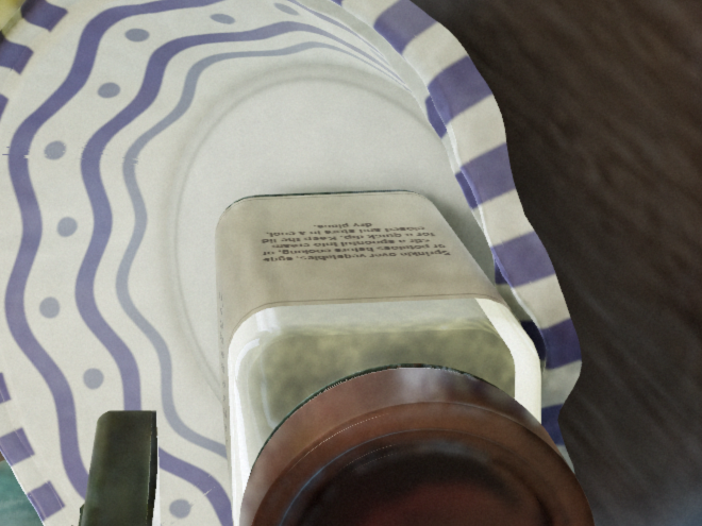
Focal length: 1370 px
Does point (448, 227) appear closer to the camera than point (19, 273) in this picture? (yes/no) Yes
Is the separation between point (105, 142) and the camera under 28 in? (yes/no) Yes
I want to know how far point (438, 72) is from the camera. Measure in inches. It's roughly 8.3 in from the lens.
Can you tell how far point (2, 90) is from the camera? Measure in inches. I'd estimate 10.6 in.
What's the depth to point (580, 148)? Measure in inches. Around 9.5 in.
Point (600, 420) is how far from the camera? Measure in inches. About 9.9 in from the camera.
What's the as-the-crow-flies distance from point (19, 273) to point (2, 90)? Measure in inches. Looks like 1.7 in.
